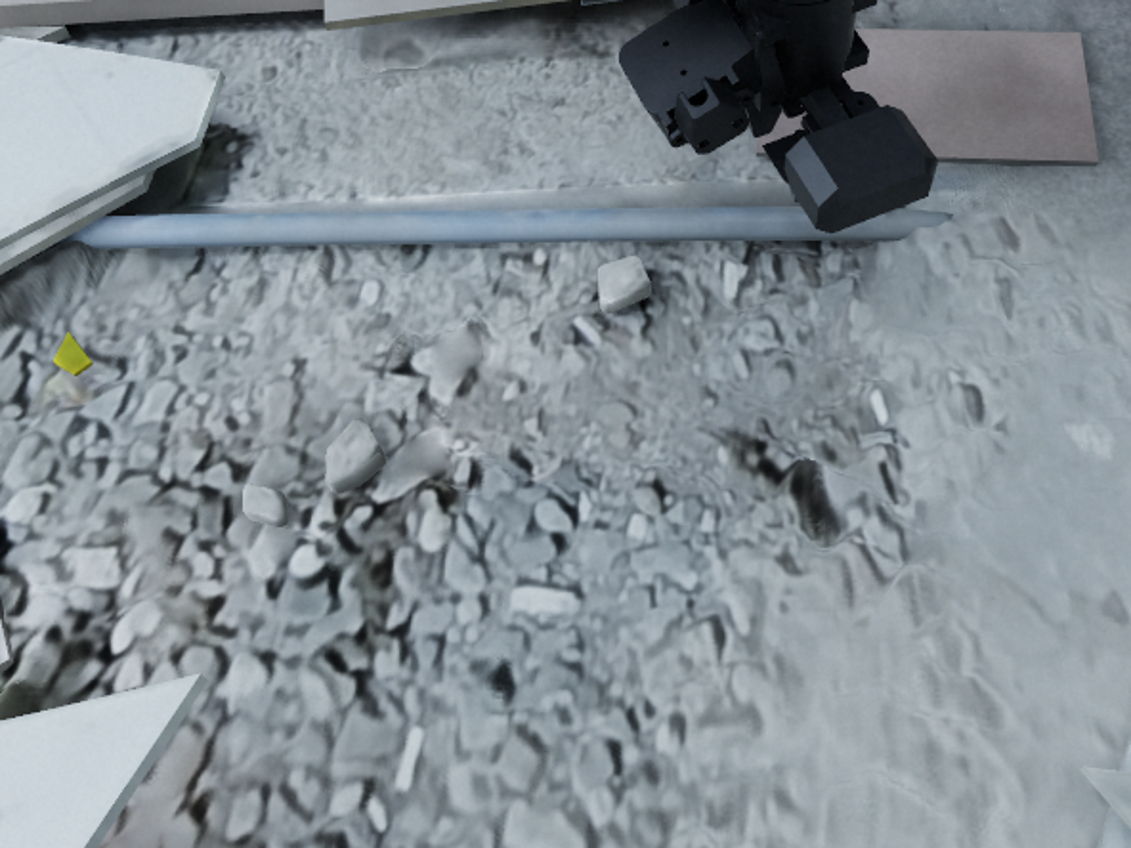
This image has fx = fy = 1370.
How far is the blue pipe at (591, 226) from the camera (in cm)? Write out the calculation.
Physical span ≈ 50.4 cm
Opposite edges: (74, 231), (943, 223)
Span in pixels = √((943 - 74)² + (231 - 223)²) = 869 px
Distance from the camera = focal length · physical span / span in pixels = 1370 · 50.4 / 869 = 79.5 cm
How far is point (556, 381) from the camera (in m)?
0.761
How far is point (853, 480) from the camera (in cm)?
70.4
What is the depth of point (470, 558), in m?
0.701
